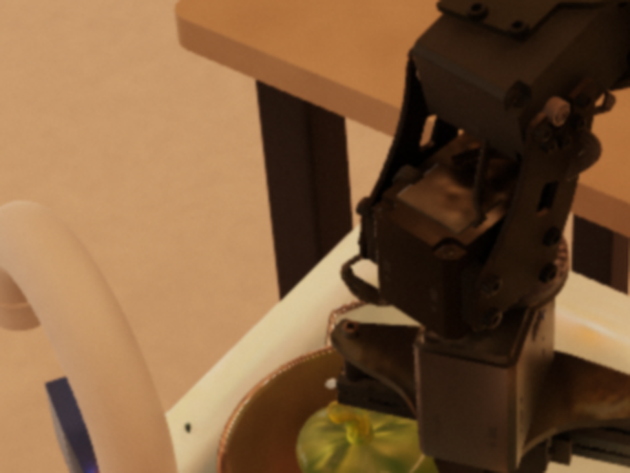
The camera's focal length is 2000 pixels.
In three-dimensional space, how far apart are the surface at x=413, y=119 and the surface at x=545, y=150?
Approximately 0.044 metres
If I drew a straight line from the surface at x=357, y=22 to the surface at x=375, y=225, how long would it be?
Approximately 0.500 metres
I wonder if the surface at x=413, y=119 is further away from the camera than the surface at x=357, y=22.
Nope
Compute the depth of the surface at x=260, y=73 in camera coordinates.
Approximately 1.011 metres
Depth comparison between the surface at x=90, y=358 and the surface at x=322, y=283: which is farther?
The surface at x=322, y=283
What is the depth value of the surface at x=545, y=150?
Approximately 0.496 metres
